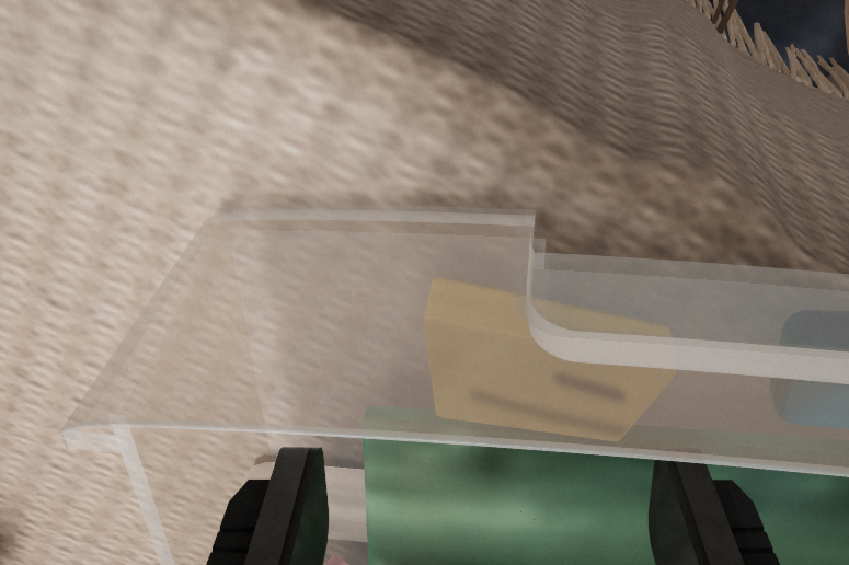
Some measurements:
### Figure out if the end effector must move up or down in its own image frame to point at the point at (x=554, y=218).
Up.

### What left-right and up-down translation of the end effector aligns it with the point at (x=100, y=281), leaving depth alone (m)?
0.087 m to the left, 0.013 m up.

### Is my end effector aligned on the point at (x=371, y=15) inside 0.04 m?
Nope.

